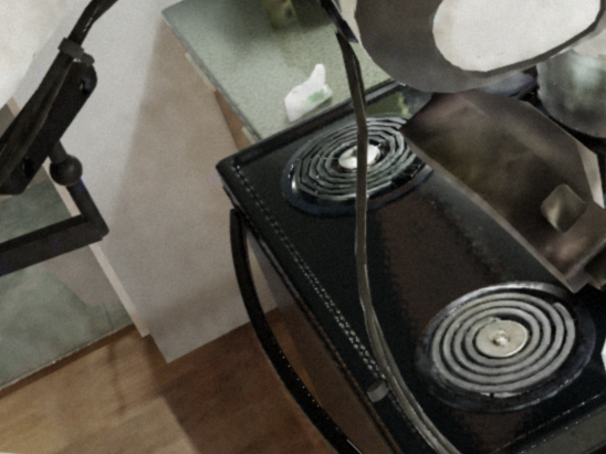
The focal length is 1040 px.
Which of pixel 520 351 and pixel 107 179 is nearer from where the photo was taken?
pixel 520 351

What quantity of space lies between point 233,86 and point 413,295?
802mm

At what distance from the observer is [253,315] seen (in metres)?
1.341

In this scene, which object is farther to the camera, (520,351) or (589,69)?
(520,351)

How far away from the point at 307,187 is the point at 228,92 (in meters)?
0.449

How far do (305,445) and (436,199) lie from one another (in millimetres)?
1146

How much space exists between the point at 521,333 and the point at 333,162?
480 millimetres

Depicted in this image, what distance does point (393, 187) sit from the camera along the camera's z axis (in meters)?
1.357

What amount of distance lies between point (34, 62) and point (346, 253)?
3.957 ft

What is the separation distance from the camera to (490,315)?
3.589 ft

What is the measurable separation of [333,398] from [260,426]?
0.955 meters

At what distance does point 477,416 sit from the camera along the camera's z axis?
99.8 cm

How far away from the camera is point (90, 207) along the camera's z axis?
0.970 m

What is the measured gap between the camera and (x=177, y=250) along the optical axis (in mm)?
2565

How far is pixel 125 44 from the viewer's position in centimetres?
228.8

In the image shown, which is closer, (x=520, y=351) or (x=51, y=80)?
(x=51, y=80)

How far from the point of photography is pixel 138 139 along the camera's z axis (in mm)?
2399

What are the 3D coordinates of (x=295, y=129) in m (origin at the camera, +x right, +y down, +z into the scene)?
(-0.011, -0.145, 1.550)

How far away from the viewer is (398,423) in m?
1.011

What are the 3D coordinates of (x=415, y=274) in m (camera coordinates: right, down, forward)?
(0.131, 0.055, 1.204)

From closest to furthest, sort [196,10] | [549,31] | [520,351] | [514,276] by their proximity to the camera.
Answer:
[549,31] → [520,351] → [514,276] → [196,10]

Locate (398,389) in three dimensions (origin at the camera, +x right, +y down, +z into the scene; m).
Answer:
(0.050, 0.085, 0.539)

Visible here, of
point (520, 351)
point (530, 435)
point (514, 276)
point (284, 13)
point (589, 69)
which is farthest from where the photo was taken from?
point (284, 13)
